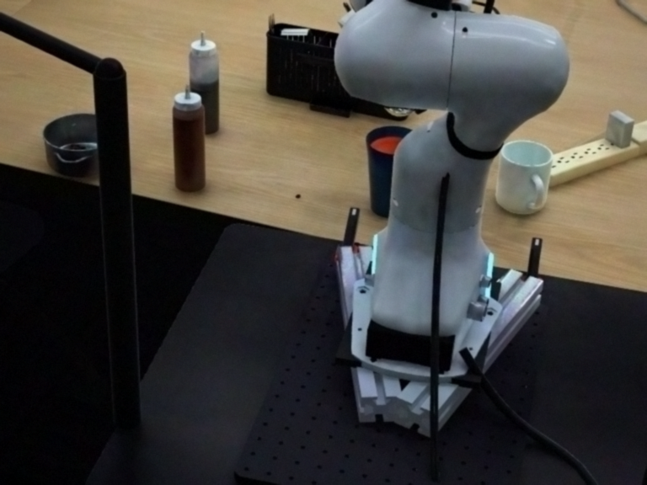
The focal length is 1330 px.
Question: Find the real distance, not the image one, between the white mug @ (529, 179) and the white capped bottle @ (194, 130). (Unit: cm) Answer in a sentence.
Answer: A string stretched from the white mug @ (529, 179) to the white capped bottle @ (194, 130) would measure 50 centimeters.

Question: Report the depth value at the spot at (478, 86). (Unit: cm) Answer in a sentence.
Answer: The spot at (478, 86) lies at roughly 142 centimeters from the camera.

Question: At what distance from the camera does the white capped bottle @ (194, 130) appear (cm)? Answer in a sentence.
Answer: The camera is separated from the white capped bottle @ (194, 130) by 198 centimeters.

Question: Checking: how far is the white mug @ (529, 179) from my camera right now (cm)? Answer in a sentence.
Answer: The camera is separated from the white mug @ (529, 179) by 198 centimeters.

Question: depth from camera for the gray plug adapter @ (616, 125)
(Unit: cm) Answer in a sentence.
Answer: The picture puts the gray plug adapter @ (616, 125) at a depth of 215 centimeters.

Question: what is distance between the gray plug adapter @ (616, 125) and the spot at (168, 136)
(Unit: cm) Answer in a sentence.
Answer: A string stretched from the gray plug adapter @ (616, 125) to the spot at (168, 136) would measure 73 centimeters.

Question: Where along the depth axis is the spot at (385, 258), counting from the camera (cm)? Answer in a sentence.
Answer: In this image, the depth of the spot at (385, 258) is roughly 157 centimeters.

